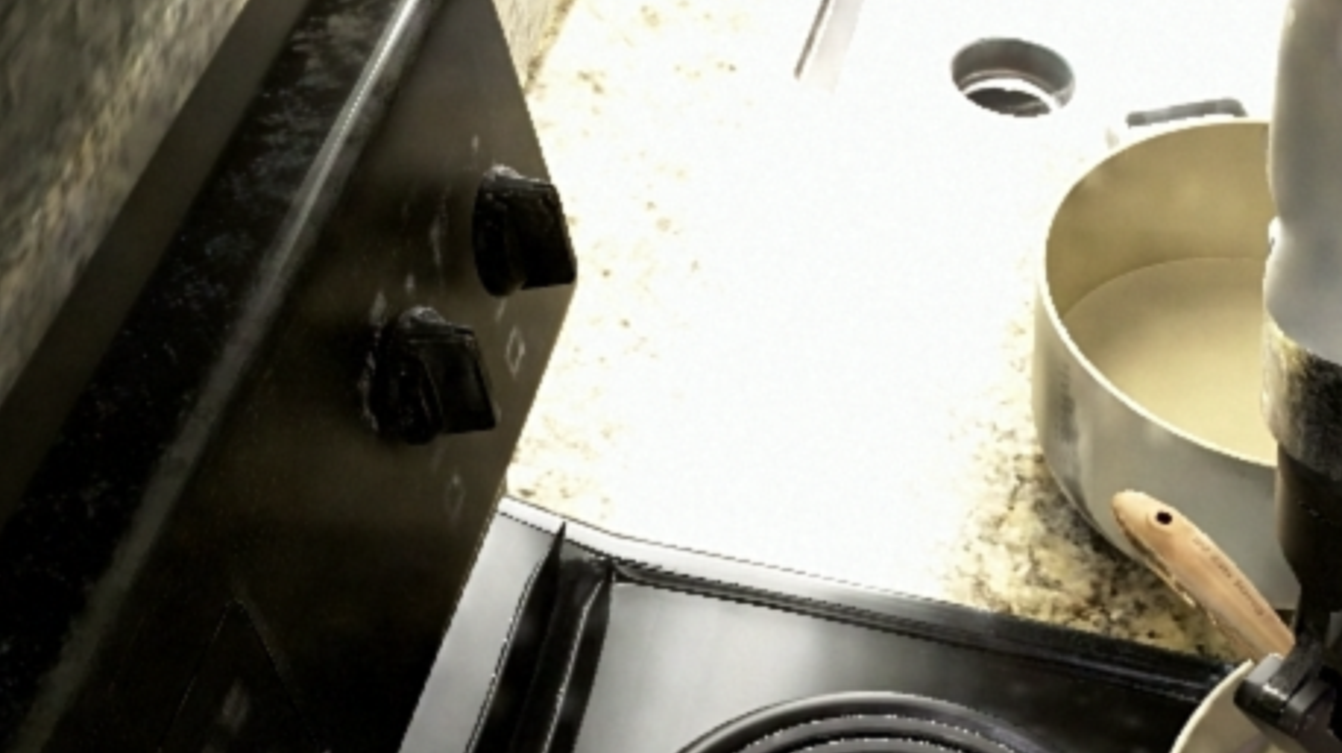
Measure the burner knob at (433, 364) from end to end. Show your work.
Physical span: about 4.2 cm
Edge pixels: (421, 307), (449, 433)
Apparent span = sqrt((449 - 421)^2 + (433 - 307)^2) = 129 px
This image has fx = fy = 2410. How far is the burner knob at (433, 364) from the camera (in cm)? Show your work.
Distance = focal length * physical span / apparent span = 2410 * 4.2 / 129 = 78.5 cm
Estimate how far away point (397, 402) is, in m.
0.75
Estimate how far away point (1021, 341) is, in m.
1.21
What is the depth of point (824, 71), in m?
1.44
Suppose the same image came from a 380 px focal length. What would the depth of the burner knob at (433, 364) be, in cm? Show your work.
Distance = focal length * physical span / apparent span = 380 * 4.2 / 129 = 12.4 cm
